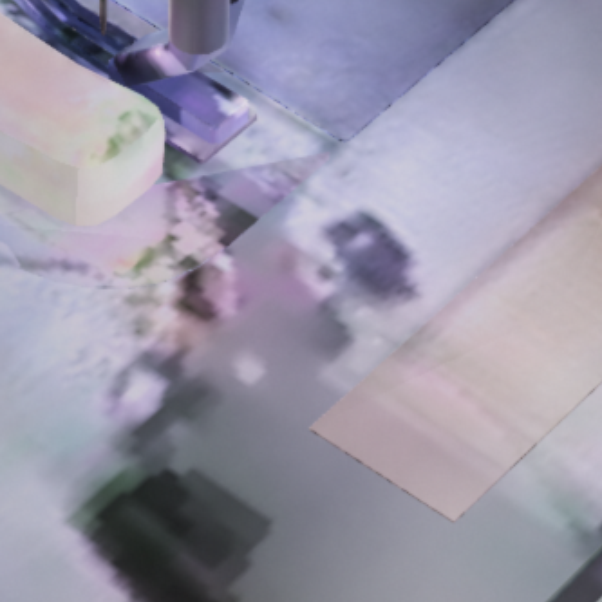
Range to pixel [138, 483]? Roughly is fine. Say it as you would aloud.
Sixteen inches
So is pixel [393, 268] further from the camera than 30 inches, would you say? Yes or no?
No
Can you tell how far pixel [389, 581] is from the camera? Roughly is fine. Say it as you would aloud.
Sixteen inches
If I drew a straight line from pixel [17, 355] to pixel [138, 483], how long would it be? Roughly is fine. Say it as you would aloud.
One inch
Along the viewing direction, how far away is pixel [534, 492]? Roughly is fine. Say it as you would aloud.
Sixteen inches
Check: pixel [563, 512] nearer than 39 inches to camera? Yes or no?
Yes
